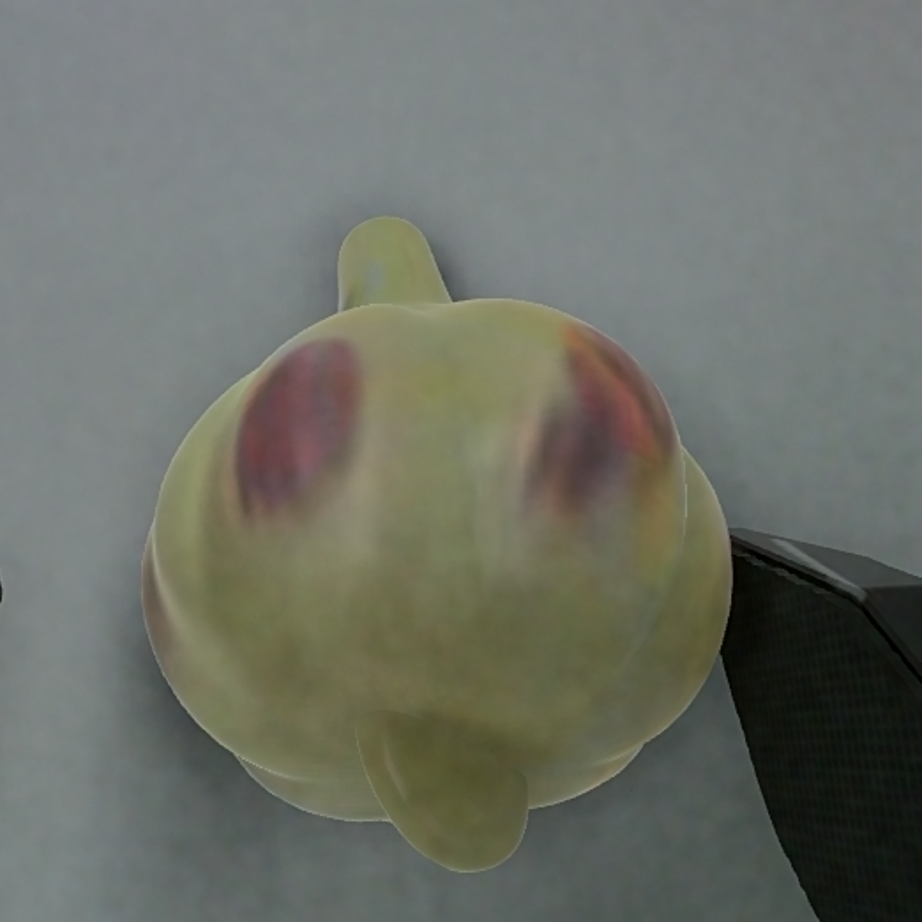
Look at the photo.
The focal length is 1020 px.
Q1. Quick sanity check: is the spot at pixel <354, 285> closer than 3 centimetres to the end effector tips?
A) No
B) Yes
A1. A

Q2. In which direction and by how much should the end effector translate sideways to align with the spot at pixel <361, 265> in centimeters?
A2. right 0.3 centimetres

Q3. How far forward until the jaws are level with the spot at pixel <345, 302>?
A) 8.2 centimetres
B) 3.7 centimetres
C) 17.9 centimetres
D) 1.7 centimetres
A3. B

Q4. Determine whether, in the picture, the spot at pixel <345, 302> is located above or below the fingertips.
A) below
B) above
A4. B

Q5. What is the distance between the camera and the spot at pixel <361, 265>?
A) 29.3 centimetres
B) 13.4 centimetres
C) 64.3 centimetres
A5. B

